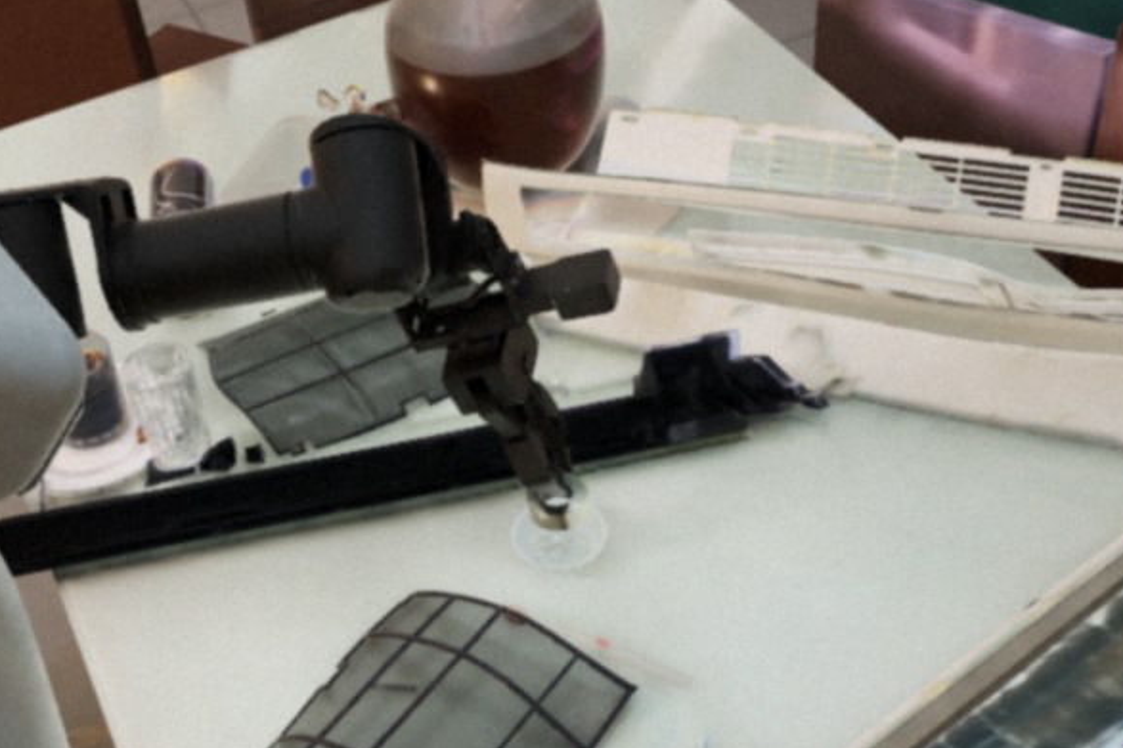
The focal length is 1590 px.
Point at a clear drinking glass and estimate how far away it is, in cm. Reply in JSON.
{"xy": [176, 418], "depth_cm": 146.1}
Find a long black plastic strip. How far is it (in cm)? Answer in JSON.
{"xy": [22, 540], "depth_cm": 145.2}
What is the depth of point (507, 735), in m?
1.23
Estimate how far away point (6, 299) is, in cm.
61.7
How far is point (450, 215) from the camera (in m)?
1.19
